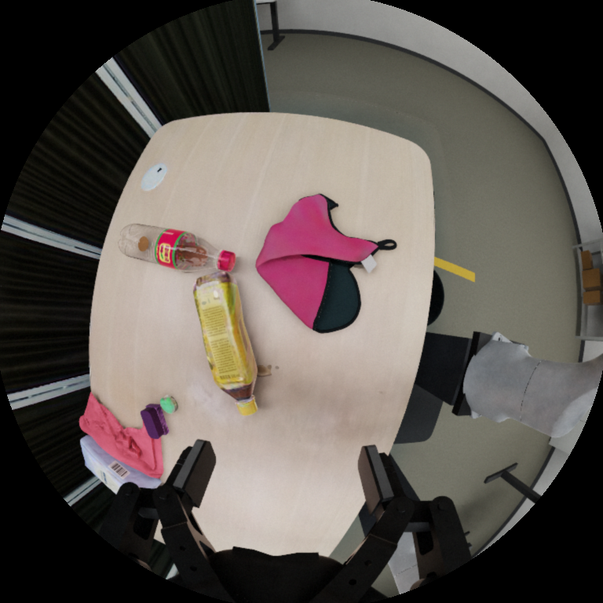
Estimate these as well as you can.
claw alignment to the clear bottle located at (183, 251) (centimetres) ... left: 16.1 and up: 12.3
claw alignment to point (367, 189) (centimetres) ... right: 12.8 and up: 23.8
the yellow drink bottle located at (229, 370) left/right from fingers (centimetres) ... left: 8.7
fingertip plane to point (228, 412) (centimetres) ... 19.0
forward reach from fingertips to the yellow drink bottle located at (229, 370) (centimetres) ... 15.7
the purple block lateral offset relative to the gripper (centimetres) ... left: 26.6
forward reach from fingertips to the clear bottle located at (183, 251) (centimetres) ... 19.3
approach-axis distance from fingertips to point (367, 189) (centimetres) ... 28.5
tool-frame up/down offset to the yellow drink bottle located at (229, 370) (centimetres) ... down: 3.7
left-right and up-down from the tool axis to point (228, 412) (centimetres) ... left: 11.5 and down: 14.3
